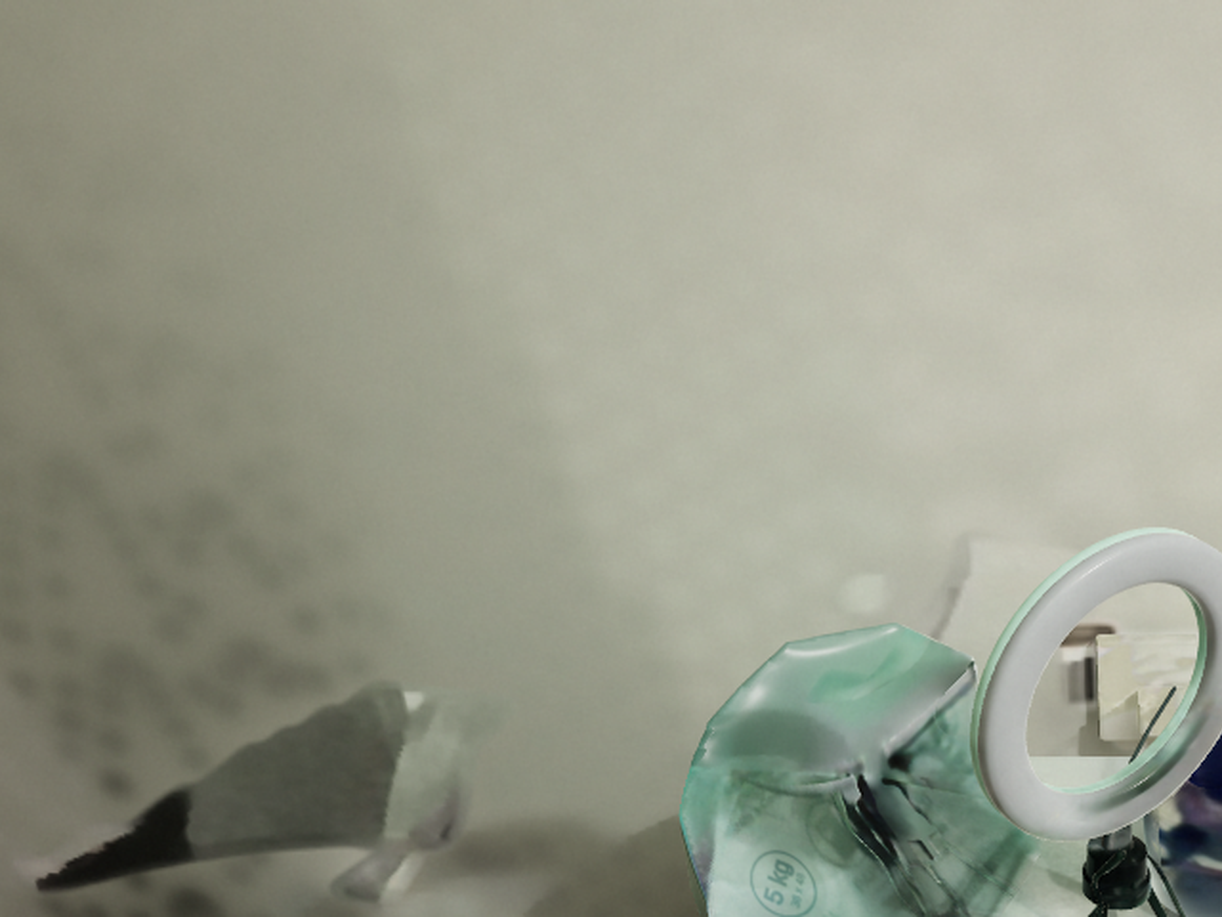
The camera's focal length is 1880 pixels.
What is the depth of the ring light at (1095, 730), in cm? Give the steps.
Physical size ≈ 16.1 cm
Opposite edges: (1059, 842), (1161, 527)
Apparent size = √((1161 - 1059)² + (842 - 527)²) = 331 px
Distance from the camera = focal length × physical size / apparent size = 1880 × 16.1 / 331 = 91.4 cm
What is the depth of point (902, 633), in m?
1.165
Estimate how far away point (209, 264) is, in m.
1.246
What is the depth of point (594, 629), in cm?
131.8
